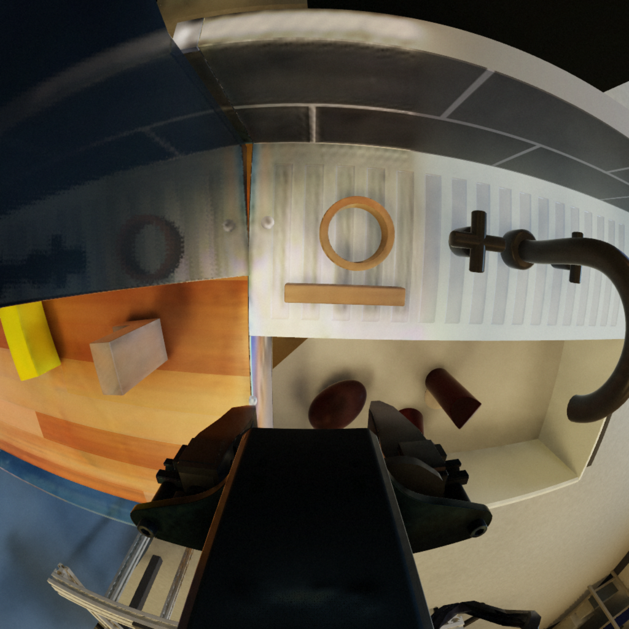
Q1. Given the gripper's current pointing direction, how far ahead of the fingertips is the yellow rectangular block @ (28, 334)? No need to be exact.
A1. about 0.03 m

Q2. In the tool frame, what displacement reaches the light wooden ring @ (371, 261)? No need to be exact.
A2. right: 0.03 m, then up: 0.07 m, then forward: 0.05 m

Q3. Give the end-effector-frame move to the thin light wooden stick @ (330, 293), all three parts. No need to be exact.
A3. right: 0.01 m, then up: 0.05 m, then forward: 0.05 m

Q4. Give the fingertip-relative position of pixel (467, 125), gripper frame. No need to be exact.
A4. right: 0.07 m, then up: 0.13 m, then forward: 0.01 m

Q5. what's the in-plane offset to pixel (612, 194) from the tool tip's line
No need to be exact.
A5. right: 0.22 m, then up: 0.13 m

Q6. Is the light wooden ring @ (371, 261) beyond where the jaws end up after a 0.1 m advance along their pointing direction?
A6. no

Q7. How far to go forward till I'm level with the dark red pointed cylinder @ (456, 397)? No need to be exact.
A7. about 0.09 m

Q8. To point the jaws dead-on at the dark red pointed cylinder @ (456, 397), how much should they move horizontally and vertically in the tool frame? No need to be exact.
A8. right: 0.12 m, then down: 0.04 m

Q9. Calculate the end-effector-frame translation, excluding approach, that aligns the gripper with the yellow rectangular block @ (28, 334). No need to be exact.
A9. left: 0.21 m, then up: 0.02 m

